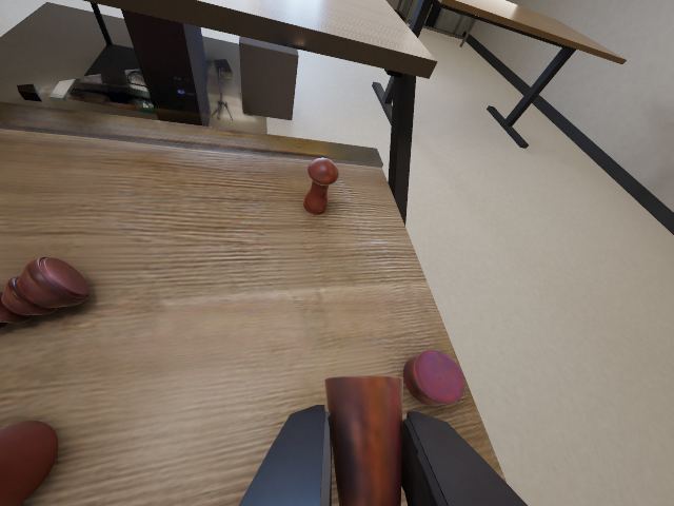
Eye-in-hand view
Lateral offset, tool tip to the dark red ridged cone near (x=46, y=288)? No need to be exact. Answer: Left 17 centimetres.
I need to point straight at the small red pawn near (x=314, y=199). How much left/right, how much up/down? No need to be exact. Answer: Left 3 centimetres and up 8 centimetres.
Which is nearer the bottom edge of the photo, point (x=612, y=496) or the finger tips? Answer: Point (x=612, y=496).
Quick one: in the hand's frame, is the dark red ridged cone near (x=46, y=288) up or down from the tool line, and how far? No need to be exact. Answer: Up 3 centimetres.
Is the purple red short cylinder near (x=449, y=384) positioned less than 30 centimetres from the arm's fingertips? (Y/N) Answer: Y.
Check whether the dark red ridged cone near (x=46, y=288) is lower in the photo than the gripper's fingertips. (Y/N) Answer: N.
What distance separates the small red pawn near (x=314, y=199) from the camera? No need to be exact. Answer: Around 25 centimetres.
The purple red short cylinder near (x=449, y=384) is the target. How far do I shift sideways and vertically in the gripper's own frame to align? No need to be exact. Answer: Right 7 centimetres and down 5 centimetres.
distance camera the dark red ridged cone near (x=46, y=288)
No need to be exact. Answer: Around 14 centimetres.
